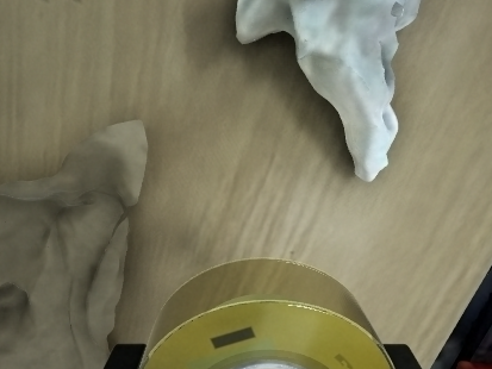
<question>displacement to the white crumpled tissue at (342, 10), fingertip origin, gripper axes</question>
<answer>Right 0.024 metres, up 0.087 metres, forward 0.040 metres</answer>
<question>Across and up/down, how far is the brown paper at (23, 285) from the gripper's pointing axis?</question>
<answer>Left 0.108 metres, down 0.024 metres</answer>
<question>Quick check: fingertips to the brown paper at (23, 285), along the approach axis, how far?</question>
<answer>0.065 metres</answer>
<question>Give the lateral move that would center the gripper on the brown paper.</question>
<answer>Left 0.108 metres</answer>
